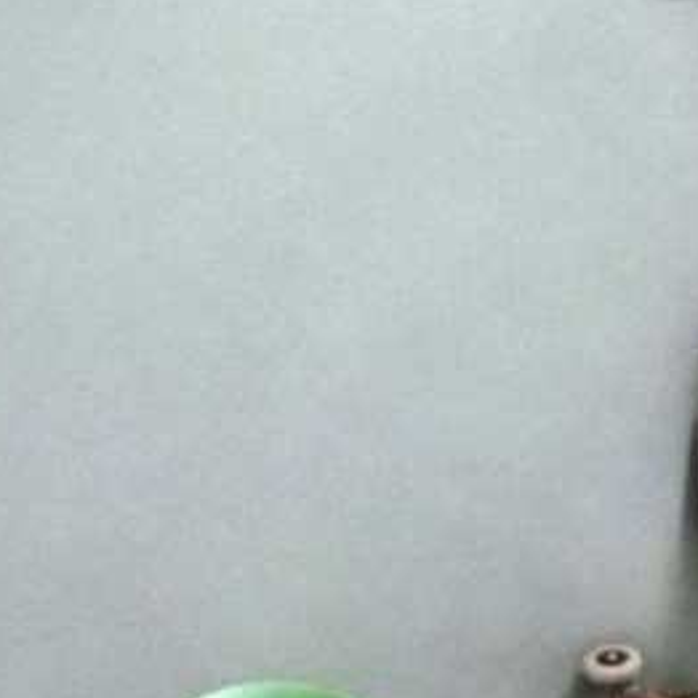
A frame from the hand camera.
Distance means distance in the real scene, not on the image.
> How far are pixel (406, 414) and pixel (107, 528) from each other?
0.099m.
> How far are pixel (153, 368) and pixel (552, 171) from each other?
0.147m.
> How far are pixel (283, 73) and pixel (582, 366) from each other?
0.137m.
